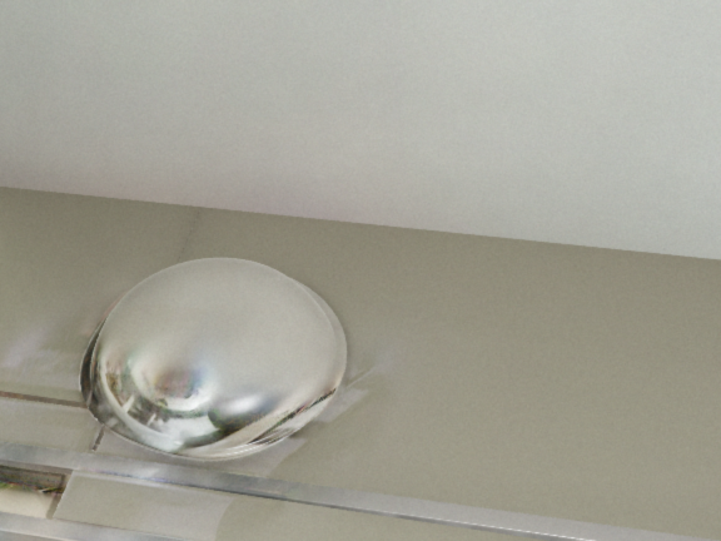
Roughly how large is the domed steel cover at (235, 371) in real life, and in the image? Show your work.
Physical size ≈ 30.9 cm
Edge pixels: (112, 310), (318, 413)
Apparent size = √((318 − 112)² + (413 − 310)²) = 230 px
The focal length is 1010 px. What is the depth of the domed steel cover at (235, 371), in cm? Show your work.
Depth = focal length × physical size ÷ apparent size = 1010 × 30.9 ÷ 230 = 135.7 cm
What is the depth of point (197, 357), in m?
1.28
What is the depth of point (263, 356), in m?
1.28
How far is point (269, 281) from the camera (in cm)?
138.4
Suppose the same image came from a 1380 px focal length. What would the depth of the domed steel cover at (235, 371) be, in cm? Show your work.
Depth = focal length × physical size ÷ apparent size = 1380 × 30.9 ÷ 230 = 185.4 cm
